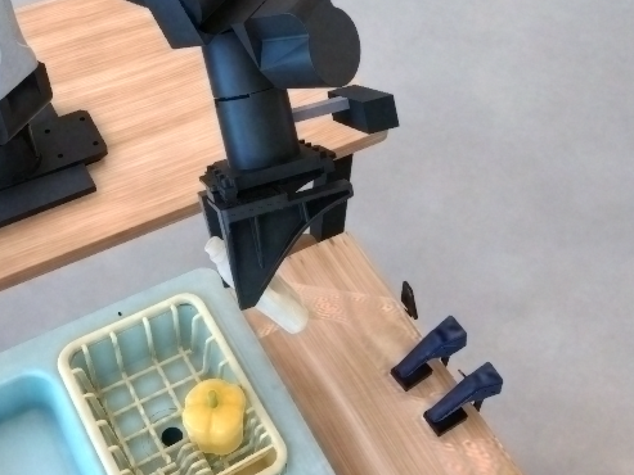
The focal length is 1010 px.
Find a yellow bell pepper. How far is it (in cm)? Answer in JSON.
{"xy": [219, 406], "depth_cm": 79.2}
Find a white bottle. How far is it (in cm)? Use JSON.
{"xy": [277, 293], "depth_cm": 76.6}
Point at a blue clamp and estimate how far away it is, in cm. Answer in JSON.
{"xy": [463, 392], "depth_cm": 88.8}
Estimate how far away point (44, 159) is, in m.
1.08
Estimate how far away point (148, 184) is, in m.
1.09
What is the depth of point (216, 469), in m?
0.84
